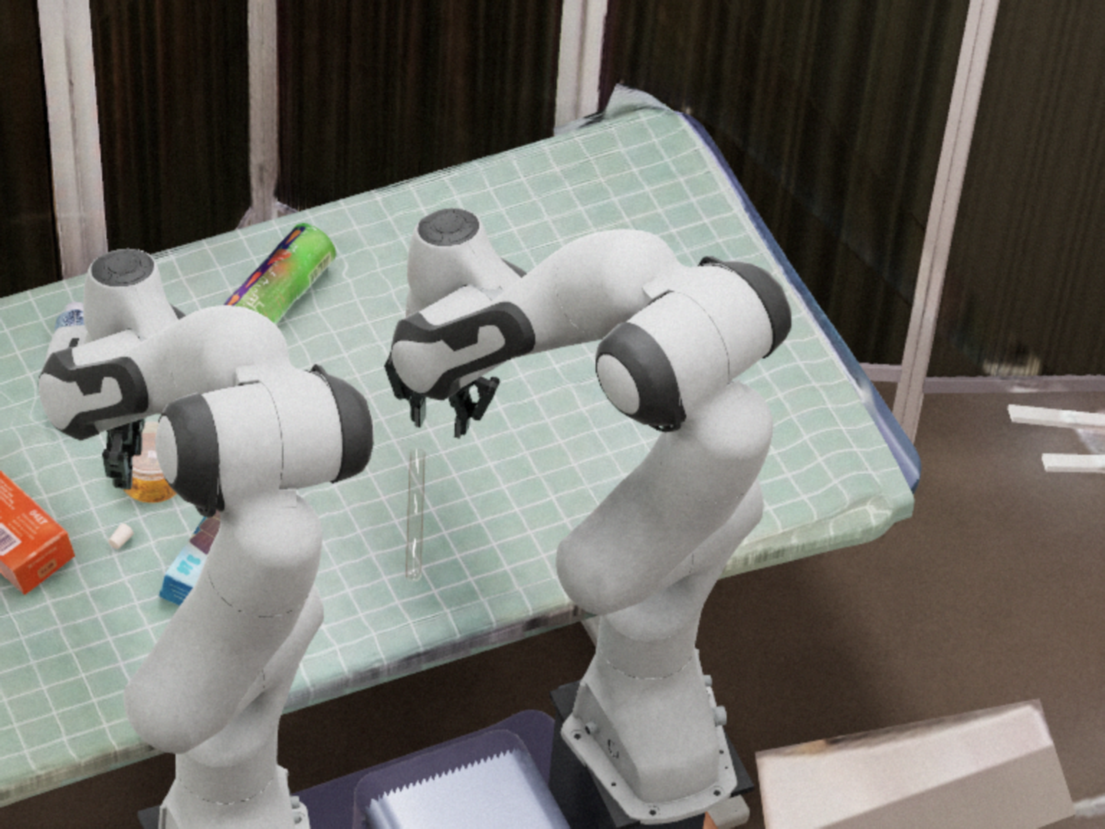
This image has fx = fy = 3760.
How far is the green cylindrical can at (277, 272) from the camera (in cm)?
473.8
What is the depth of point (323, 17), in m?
5.236
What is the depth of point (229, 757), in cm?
401.7
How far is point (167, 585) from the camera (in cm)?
440.2
